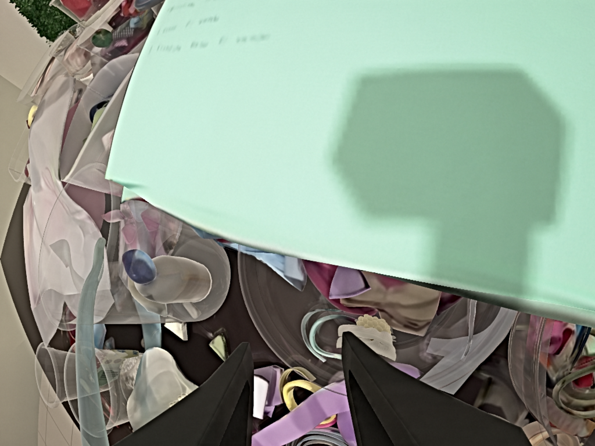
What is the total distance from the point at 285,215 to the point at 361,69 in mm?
39

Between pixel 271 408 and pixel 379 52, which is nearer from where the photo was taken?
pixel 379 52

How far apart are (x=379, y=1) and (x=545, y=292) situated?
0.262ft

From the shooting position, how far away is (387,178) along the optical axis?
0.056m

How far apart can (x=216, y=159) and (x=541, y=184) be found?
0.081m

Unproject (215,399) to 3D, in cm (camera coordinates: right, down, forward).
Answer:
(-2.0, 4.3, 6.2)

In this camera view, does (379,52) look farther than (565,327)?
No

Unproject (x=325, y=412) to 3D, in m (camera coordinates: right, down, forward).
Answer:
(0.020, 0.134, 0.179)

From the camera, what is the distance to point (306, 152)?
6.6cm

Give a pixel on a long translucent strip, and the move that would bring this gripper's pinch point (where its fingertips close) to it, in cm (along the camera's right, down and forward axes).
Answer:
(91,418), offset (-5.4, 0.3, -5.4)

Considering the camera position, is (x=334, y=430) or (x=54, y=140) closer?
(x=334, y=430)

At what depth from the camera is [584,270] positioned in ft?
0.118

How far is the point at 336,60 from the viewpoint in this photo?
0.066m

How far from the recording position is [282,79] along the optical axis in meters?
0.073

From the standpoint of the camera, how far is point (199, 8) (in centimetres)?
10.3

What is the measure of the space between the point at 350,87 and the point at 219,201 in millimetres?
45

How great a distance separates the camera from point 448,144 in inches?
2.02

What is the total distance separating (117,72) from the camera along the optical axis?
0.347m
